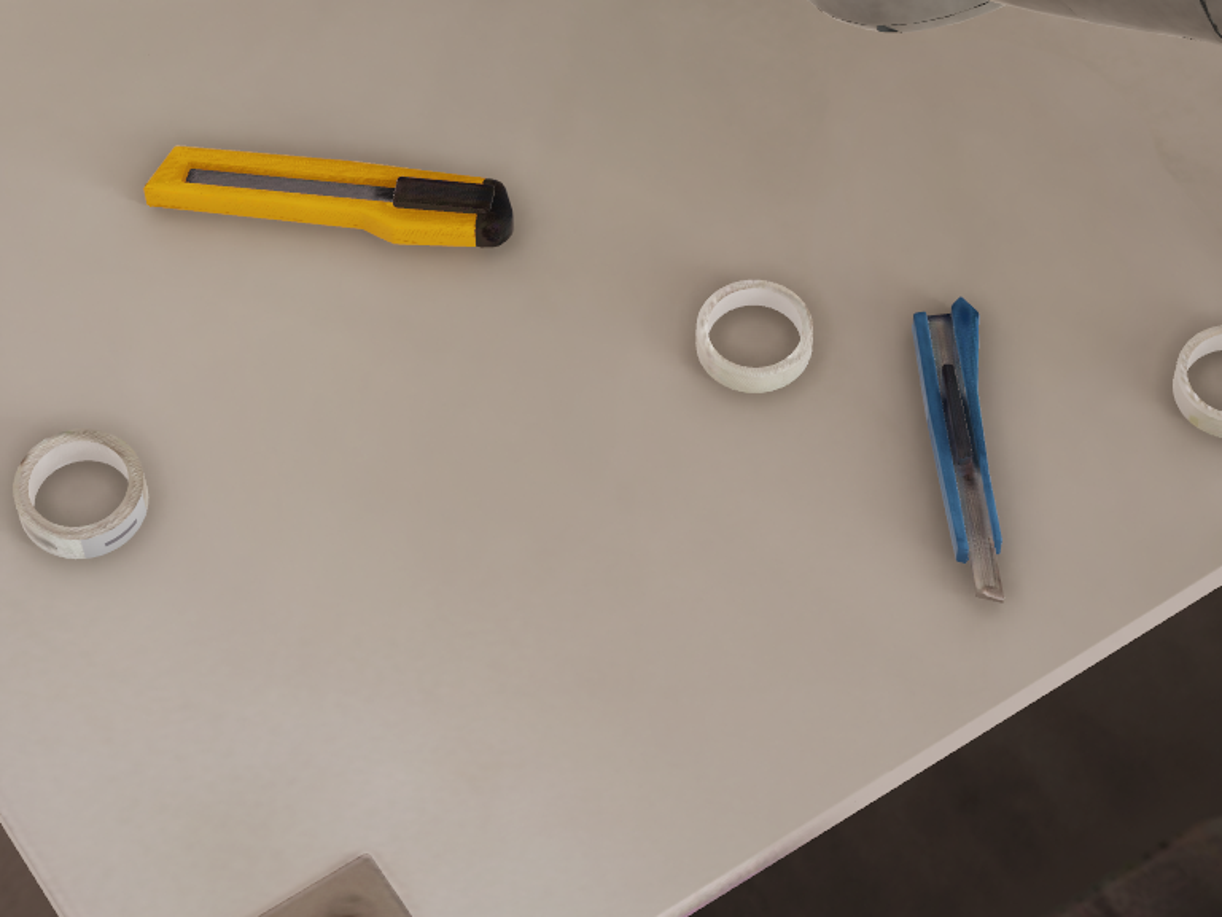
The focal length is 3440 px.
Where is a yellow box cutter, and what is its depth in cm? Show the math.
Location: (247, 191)
Opposite edges: (153, 174), (513, 220)
Apparent size = sqrt((513 - 153)^2 + (220 - 174)^2) = 363 px
Actual size ≈ 14.6 cm
Distance from the camera = focal length * actual size / apparent size = 3440 * 14.6 / 363 = 138.4 cm
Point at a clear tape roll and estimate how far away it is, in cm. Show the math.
Location: (737, 293)
Opposite edges: (696, 336), (813, 336)
Apparent size = 813 - 696 = 117 px
Actual size ≈ 4.5 cm
Distance from the camera = focal length * actual size / apparent size = 3440 * 4.5 / 117 = 132.3 cm
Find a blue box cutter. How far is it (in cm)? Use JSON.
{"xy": [941, 355], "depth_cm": 132.9}
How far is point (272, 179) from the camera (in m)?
1.38
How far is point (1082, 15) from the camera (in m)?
0.97
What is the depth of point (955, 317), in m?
1.33
